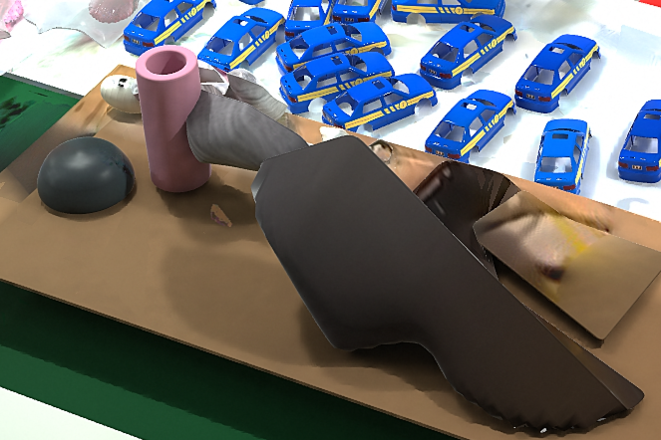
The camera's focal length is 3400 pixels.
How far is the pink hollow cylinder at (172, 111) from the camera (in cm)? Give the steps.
Actual size ≈ 16.3 cm
Endpoints: (163, 45), (184, 191)
Size in pixels = sqrt((184 - 163)^2 + (191 - 45)^2) = 148 px
Distance = focal length * actual size / size in pixels = 3400 * 16.3 / 148 = 374.5 cm
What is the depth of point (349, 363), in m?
3.415
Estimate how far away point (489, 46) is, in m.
3.876
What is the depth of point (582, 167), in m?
3.690
